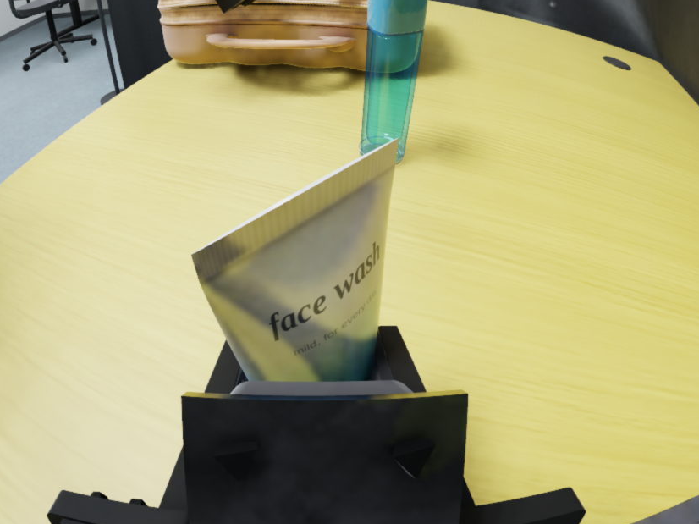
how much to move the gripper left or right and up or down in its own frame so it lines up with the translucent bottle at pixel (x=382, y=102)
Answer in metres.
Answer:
right: 0.048 m; up: 0.089 m
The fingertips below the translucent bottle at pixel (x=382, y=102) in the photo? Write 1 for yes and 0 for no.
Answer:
1
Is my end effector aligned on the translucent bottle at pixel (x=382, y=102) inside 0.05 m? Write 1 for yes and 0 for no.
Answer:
0
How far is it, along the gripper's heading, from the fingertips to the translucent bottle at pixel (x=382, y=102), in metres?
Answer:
0.175 m
